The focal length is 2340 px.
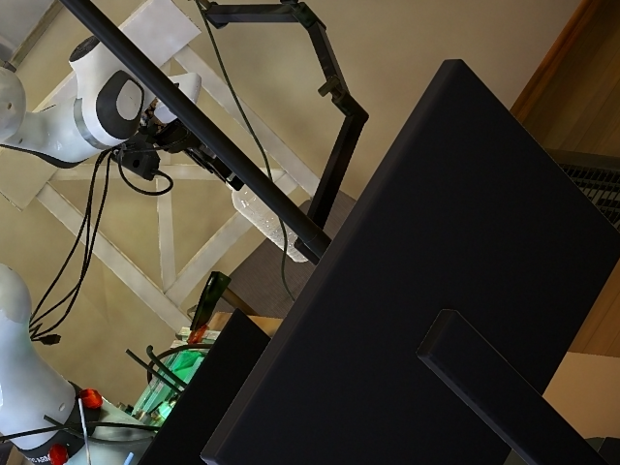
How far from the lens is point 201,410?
2.95 metres

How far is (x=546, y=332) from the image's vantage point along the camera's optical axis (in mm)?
2518

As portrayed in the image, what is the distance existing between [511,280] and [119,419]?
2.730 feet

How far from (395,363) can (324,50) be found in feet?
3.26

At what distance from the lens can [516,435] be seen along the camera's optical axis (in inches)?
96.92

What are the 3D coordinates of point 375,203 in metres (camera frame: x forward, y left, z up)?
(2.366, -0.066, 0.029)

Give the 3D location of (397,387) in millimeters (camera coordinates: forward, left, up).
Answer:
(2392, -90, -158)

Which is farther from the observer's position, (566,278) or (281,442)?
(566,278)

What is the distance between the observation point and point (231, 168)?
2.98 m

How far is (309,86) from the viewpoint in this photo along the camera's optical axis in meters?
4.36

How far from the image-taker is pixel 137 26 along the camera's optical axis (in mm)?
3846

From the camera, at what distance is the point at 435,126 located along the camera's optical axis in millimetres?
2411

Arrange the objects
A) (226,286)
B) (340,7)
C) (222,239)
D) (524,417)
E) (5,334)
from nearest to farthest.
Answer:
(524,417) → (5,334) → (226,286) → (222,239) → (340,7)

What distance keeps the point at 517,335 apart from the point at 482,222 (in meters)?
0.13

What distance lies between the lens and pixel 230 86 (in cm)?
347.7

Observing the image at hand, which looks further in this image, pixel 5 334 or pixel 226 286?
pixel 226 286

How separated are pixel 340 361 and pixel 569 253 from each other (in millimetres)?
331
